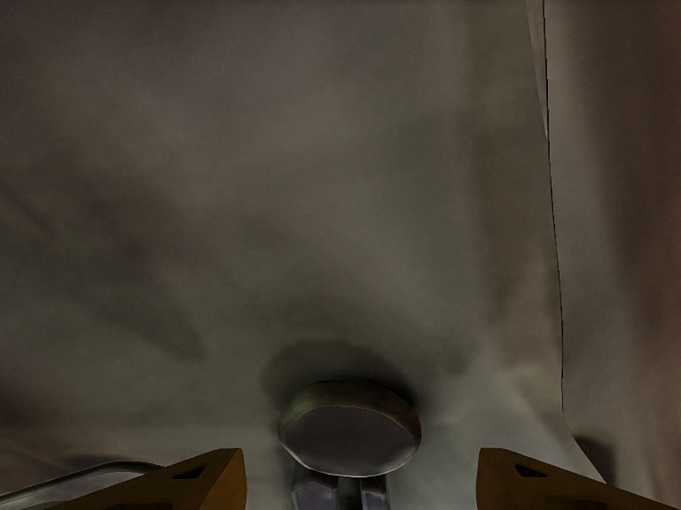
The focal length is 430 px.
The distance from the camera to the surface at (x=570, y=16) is 1.7 inches.
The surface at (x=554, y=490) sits 2.7 inches from the camera.
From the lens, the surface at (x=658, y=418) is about 3.4 inches away.
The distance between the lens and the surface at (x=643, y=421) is 3.4 inches.
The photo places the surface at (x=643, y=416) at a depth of 3.3 inches.
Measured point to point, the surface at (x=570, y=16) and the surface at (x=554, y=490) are 2.7 inches apart.
